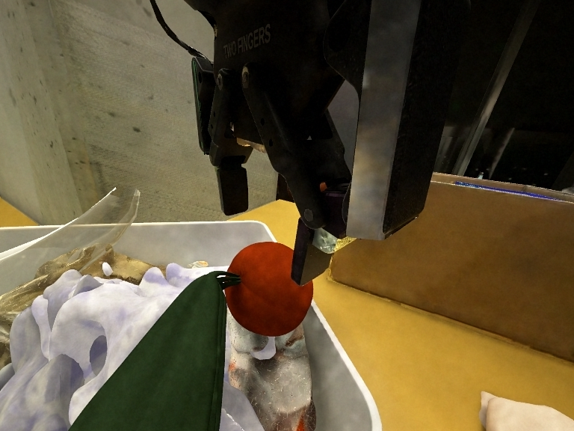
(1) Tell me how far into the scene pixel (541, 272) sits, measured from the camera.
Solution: 30.3 cm
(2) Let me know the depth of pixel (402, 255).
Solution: 37.5 cm
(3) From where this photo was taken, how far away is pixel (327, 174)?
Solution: 7.2 cm
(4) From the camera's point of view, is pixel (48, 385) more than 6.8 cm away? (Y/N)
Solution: Y
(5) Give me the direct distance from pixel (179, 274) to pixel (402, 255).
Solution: 39.0 cm
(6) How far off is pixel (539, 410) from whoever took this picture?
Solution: 21.1 cm
